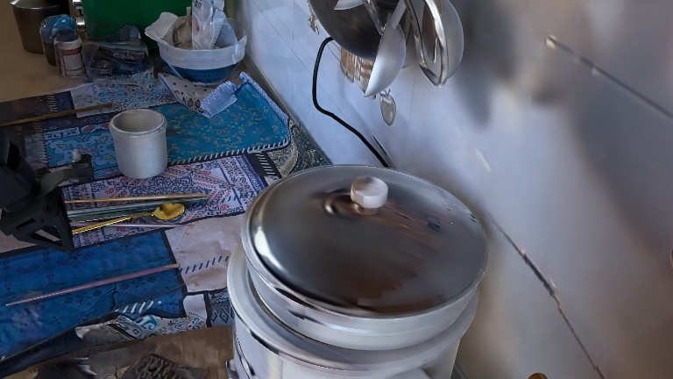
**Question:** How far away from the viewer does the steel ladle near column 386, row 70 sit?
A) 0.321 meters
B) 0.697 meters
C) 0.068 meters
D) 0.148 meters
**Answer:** B

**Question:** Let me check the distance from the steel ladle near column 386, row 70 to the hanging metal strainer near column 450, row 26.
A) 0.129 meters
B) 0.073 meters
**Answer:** A

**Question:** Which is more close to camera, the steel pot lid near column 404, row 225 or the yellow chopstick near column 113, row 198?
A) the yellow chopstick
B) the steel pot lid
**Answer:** B

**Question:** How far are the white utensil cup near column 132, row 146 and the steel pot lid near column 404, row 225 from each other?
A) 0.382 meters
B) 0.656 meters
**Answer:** B

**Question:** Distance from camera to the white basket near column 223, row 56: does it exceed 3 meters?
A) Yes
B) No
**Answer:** B

